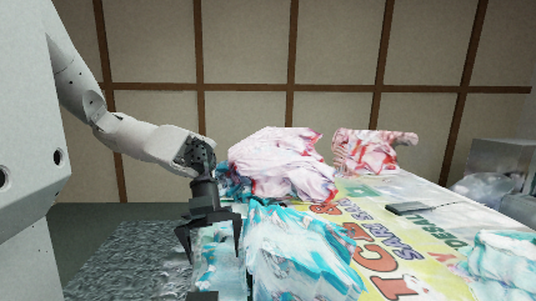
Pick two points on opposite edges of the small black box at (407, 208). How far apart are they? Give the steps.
True span ≈ 14.6 cm
Edges: (387, 210), (430, 206)
Apparent span = sqrt((430 - 387)^2 + (210 - 206)^2) = 43 px
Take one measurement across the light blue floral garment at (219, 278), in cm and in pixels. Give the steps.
True span ≈ 8.5 cm
Edges: (196, 285), (237, 273)
Apparent span = sqrt((237 - 196)^2 + (285 - 273)^2) = 43 px
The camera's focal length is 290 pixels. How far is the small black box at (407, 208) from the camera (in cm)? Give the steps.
Depth = focal length * true span / apparent span = 290 * 14.6 / 43 = 98.5 cm
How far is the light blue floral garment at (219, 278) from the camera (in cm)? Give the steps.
Depth = focal length * true span / apparent span = 290 * 8.5 / 43 = 57.3 cm
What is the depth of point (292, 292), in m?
0.490
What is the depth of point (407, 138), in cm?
130.0
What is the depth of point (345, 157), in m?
1.372
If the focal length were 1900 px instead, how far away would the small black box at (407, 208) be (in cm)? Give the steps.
Depth = focal length * true span / apparent span = 1900 * 14.6 / 43 = 645.1 cm
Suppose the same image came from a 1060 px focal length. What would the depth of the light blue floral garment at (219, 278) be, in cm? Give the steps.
Depth = focal length * true span / apparent span = 1060 * 8.5 / 43 = 209.5 cm
